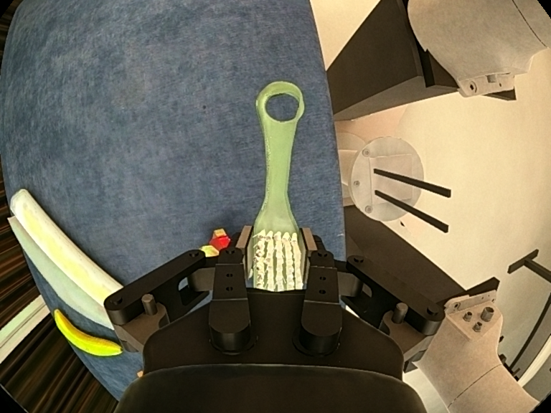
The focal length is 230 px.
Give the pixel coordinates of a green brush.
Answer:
(283, 272)

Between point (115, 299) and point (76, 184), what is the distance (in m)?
0.290

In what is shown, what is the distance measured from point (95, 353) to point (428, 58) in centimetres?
71.5

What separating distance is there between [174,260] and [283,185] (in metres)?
0.079

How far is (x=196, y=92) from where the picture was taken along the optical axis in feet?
0.712

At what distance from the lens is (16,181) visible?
232 mm

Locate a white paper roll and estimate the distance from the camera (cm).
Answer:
(68, 279), 26.7 cm

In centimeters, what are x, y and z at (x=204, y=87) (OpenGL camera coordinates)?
(-7.6, 12.7, -21.6)

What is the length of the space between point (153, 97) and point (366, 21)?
0.355 m

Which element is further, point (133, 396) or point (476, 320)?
point (476, 320)

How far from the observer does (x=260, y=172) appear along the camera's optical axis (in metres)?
0.241

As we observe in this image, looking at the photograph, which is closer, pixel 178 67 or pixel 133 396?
pixel 133 396

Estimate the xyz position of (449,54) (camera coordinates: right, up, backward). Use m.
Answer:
(0.198, 0.173, -0.167)

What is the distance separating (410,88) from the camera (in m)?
0.284

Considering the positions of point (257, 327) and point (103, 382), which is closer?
point (257, 327)

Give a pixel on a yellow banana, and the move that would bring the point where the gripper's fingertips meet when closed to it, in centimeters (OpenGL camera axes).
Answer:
[89, 344], offset (-36.7, -24.7, -13.3)

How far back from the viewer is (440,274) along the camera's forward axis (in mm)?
384

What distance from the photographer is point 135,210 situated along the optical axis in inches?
9.84

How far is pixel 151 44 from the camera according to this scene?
0.650ft

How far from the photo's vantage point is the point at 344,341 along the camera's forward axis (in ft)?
0.198
